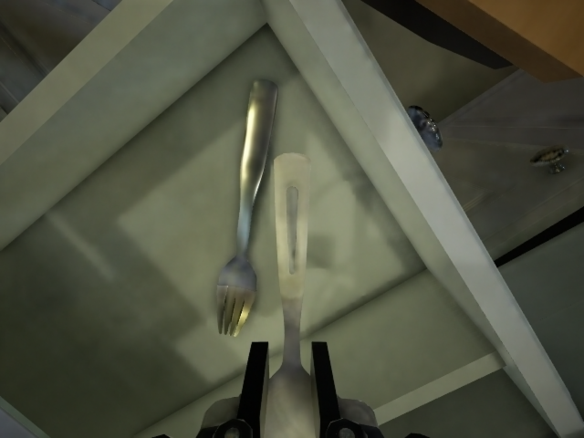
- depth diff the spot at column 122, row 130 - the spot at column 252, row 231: -4.4 cm
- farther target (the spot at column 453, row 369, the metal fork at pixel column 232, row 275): the metal fork at pixel column 232, row 275
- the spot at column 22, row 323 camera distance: 28.2 cm
